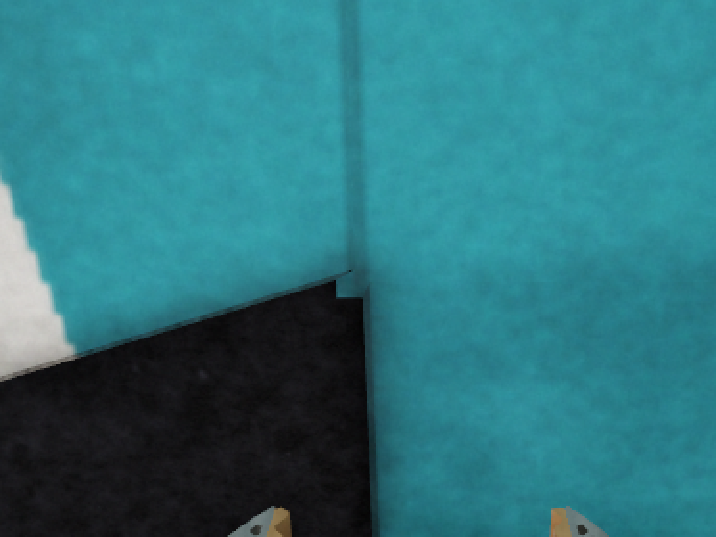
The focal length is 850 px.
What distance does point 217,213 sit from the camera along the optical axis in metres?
0.106

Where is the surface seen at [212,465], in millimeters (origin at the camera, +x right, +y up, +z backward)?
(-21, -28, -123)

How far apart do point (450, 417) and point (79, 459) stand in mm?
54

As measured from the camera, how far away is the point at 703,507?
114 mm

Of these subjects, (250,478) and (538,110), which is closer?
(538,110)

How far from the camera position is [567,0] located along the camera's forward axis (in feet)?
0.306

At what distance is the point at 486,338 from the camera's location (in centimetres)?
10.8

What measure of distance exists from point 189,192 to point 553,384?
5.2cm

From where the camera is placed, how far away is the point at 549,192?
10.1 cm

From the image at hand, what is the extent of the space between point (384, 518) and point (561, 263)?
0.146ft

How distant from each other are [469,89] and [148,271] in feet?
0.150

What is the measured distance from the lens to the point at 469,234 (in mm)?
103

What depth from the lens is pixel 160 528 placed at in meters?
0.128

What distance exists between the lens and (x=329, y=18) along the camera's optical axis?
0.316ft

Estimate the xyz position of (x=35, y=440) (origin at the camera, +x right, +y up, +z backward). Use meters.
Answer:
(-0.046, -0.025, -0.124)

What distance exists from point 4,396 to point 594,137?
0.087m

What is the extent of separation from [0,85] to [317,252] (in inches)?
1.62

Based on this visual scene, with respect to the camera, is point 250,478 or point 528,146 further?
point 250,478

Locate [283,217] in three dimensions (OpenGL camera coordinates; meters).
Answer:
(-0.009, 0.006, -0.105)

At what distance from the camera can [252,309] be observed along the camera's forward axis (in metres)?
0.114
